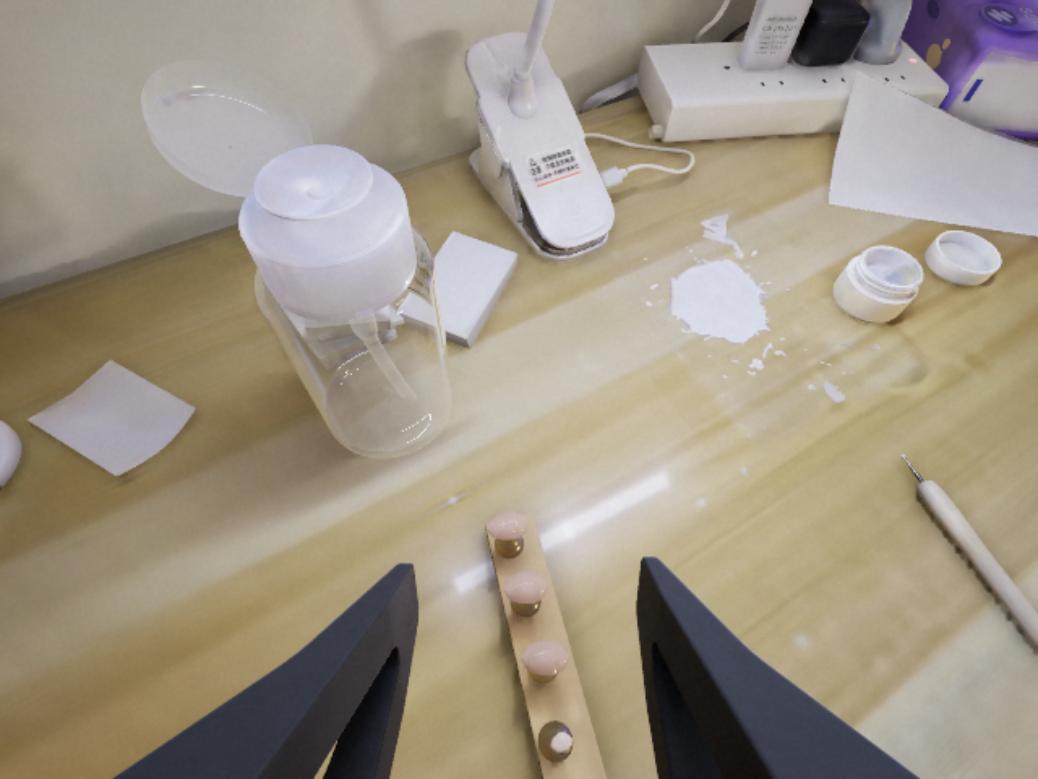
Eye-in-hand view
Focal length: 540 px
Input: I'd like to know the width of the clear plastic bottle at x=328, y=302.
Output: 5.5 centimetres
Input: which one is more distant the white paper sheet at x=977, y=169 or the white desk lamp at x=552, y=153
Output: The white paper sheet
